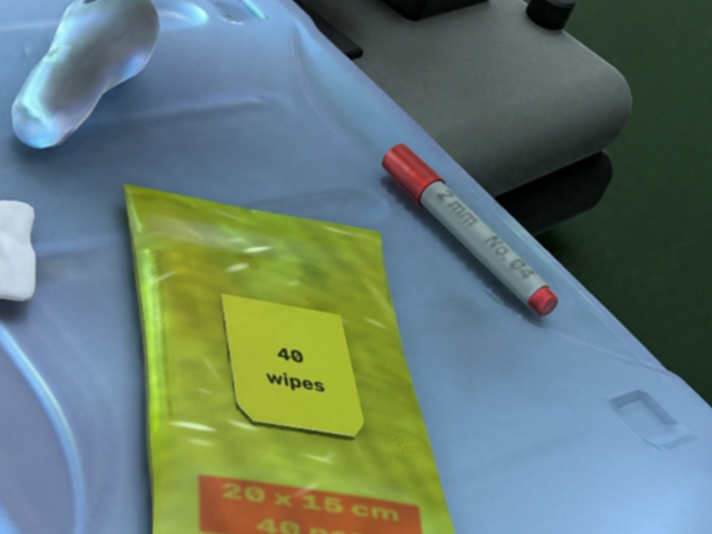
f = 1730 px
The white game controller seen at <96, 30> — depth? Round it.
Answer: 94 centimeters.
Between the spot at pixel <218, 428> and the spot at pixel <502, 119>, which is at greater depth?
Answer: The spot at pixel <502, 119>.
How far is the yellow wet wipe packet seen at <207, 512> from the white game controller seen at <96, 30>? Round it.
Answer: 32 centimeters.
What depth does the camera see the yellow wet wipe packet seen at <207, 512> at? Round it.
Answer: 73 centimeters.
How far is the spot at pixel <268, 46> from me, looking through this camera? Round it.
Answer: 109 centimeters.
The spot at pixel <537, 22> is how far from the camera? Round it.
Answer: 159 centimeters.
